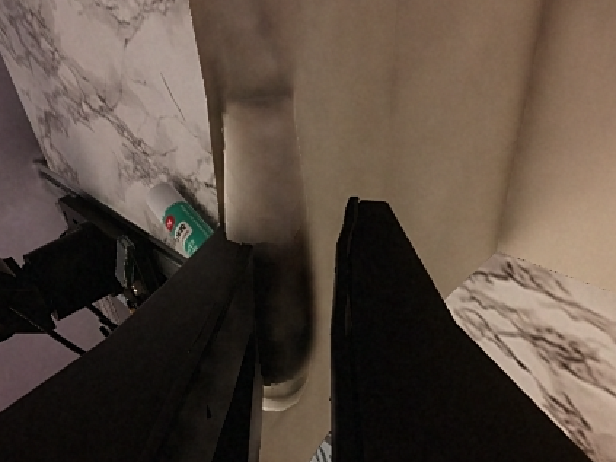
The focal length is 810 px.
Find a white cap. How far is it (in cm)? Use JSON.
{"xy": [159, 201], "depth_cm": 47.6}
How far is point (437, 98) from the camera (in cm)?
14.9
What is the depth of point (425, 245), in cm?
17.4
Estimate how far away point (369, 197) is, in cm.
14.2
